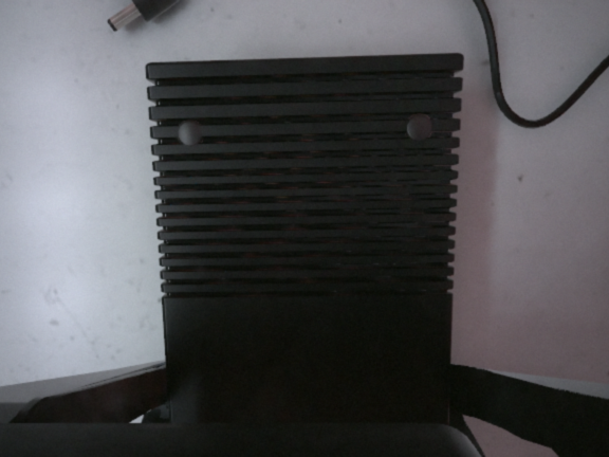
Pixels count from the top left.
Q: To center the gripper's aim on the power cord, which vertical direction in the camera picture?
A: up
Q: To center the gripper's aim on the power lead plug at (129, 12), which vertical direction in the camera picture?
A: up
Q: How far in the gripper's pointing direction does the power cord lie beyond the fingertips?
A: 1.1 centimeters
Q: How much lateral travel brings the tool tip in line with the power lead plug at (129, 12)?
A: 4.9 centimeters to the left
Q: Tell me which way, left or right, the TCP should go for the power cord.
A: right
